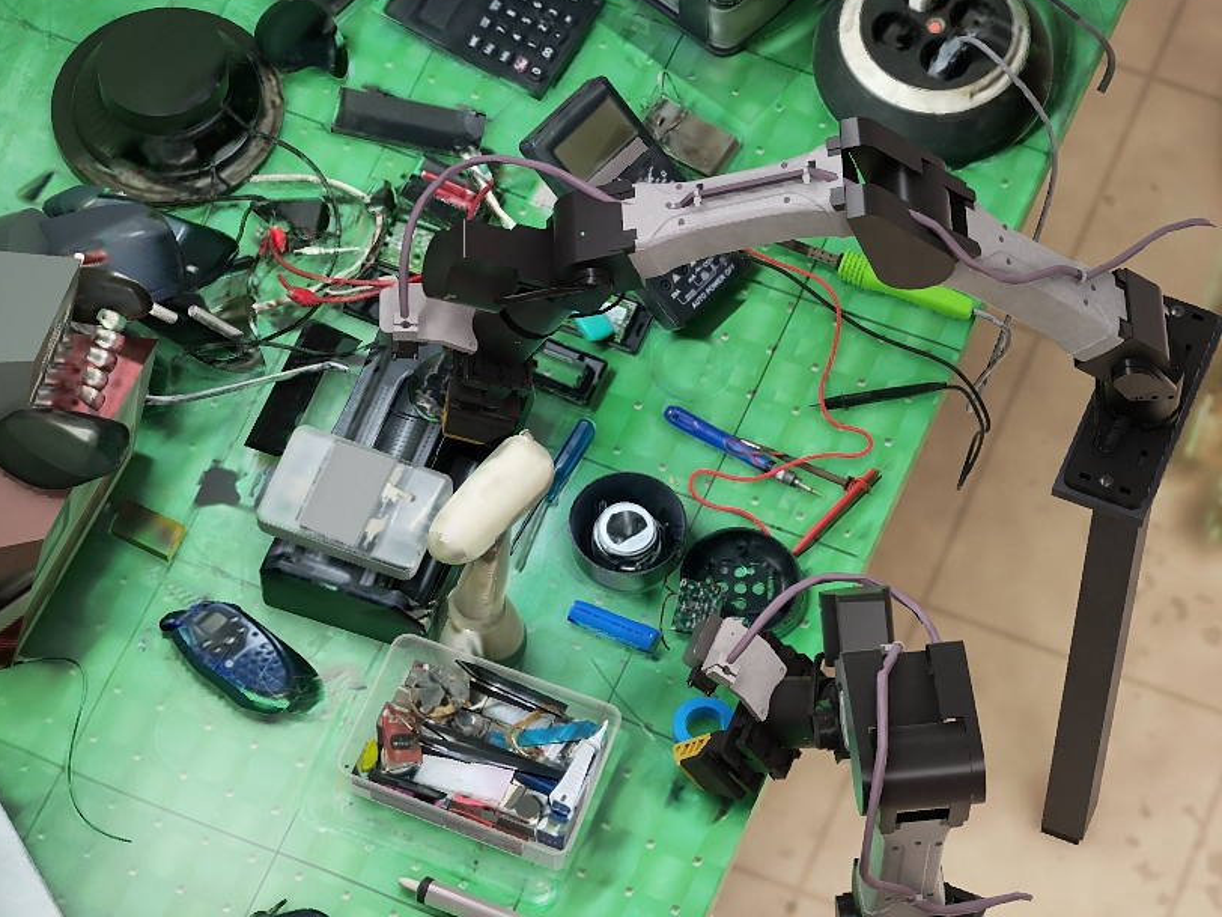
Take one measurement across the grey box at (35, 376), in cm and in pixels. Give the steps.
Real size ≈ 18.7 cm
Endpoints: (18, 480), (57, 256)
Apparent size = √((57 - 18)² + (480 - 256)²) = 227 px
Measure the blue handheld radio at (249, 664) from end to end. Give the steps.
Real size ≈ 14.0 cm
Endpoints: (182, 609), (310, 713)
Apparent size = √((310 - 182)² + (713 - 609)²) = 165 px
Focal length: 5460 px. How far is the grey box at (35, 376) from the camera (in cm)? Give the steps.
Depth = focal length × real size / apparent size = 5460 × 18.7 / 227 = 449.8 cm
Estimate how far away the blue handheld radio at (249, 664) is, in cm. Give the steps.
Depth = focal length × real size / apparent size = 5460 × 14.0 / 165 = 463.3 cm
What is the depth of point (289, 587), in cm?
443.9
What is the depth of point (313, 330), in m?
4.563
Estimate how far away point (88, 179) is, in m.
4.678
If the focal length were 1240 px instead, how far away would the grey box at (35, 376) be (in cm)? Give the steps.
Depth = focal length × real size / apparent size = 1240 × 18.7 / 227 = 102.1 cm
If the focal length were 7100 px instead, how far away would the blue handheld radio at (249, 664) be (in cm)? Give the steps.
Depth = focal length × real size / apparent size = 7100 × 14.0 / 165 = 602.4 cm
